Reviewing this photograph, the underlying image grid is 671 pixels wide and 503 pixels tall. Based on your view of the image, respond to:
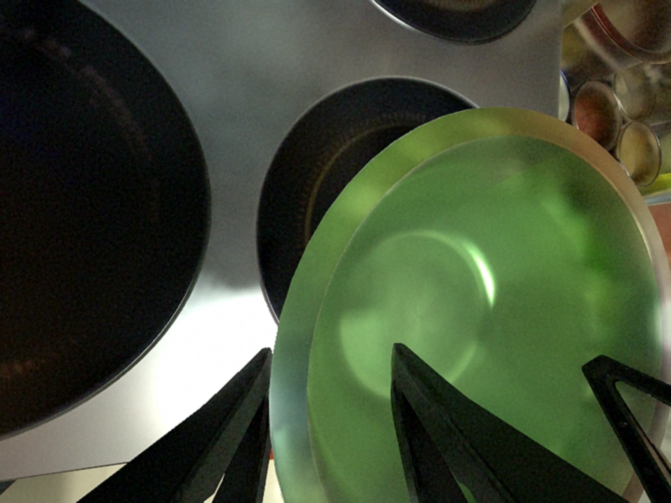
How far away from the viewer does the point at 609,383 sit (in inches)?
5.47

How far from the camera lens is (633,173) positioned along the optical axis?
491 millimetres

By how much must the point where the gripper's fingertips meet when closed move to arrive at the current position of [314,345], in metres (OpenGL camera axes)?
(-0.010, -0.009, -0.040)

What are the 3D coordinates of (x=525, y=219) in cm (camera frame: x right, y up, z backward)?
(12.0, 2.0, -16.0)

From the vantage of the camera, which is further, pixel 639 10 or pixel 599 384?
pixel 639 10

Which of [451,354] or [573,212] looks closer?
[573,212]

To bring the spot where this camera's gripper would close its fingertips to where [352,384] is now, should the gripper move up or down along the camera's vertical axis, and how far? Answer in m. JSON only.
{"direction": "down", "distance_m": 0.046}

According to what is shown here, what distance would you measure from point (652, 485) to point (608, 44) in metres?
0.501

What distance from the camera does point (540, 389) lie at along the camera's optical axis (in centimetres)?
16.8

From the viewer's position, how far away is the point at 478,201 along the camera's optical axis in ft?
0.527

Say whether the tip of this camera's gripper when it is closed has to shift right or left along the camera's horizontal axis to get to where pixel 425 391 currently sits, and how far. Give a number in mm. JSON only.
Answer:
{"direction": "right", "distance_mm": 24}

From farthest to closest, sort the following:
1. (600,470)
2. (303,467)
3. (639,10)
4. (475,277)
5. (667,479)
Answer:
1. (639,10)
2. (475,277)
3. (600,470)
4. (667,479)
5. (303,467)

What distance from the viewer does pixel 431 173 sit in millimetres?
125

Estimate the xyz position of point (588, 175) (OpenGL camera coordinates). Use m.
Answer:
(0.122, 0.036, -0.122)

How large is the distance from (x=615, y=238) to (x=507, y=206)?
0.053 metres

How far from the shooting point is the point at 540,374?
17.2 cm

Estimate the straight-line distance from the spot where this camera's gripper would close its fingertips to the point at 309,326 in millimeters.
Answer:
24

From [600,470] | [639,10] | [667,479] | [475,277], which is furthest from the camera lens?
[639,10]

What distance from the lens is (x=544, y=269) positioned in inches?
6.73

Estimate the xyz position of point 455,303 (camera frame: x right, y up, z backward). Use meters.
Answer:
(0.090, -0.039, -0.190)

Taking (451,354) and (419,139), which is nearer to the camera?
(419,139)

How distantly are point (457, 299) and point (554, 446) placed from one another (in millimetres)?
96

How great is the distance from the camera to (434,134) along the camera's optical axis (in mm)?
91

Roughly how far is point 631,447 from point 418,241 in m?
0.148

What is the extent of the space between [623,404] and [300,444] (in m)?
0.174

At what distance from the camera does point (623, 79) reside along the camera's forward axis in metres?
0.489

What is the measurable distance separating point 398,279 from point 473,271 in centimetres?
6.4
